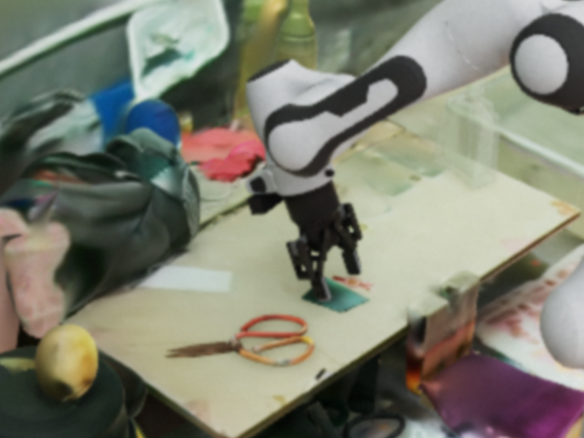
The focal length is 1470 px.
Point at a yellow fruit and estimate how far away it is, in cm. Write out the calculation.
Position in the image: (68, 379)
Edge pixels: (66, 324), (66, 401)
Span in pixels = 401 - 324 = 77 px
Actual span ≈ 9.6 cm
Depth = focal length × actual span / span in pixels = 1470 × 9.6 / 77 = 183.3 cm
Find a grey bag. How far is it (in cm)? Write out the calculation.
Position in the image: (87, 200)
Edge pixels: (5, 269), (182, 158)
Span in pixels = √((182 - 5)² + (269 - 158)²) = 209 px
Actual span ≈ 31.7 cm
Depth = focal length × actual span / span in pixels = 1470 × 31.7 / 209 = 223.0 cm
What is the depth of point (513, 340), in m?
2.261
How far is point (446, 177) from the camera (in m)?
2.433
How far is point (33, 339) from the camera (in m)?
2.286
